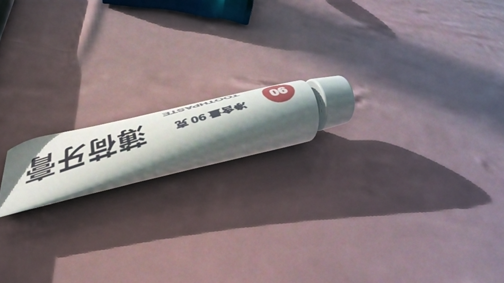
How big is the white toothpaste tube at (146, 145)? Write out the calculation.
True size ≈ 15.4 cm
Opposite edges: (1, 181), (317, 103)
Apparent size = √((317 - 1)² + (181 - 103)²) = 325 px
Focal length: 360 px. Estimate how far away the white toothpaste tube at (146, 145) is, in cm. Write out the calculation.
Distance = focal length × true size / apparent size = 360 × 15.4 / 325 = 17.1 cm
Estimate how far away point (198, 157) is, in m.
0.172
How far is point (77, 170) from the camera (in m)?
0.164
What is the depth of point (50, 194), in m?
0.157
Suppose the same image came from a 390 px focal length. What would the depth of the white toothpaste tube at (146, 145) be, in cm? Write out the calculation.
Distance = focal length × true size / apparent size = 390 × 15.4 / 325 = 18.5 cm
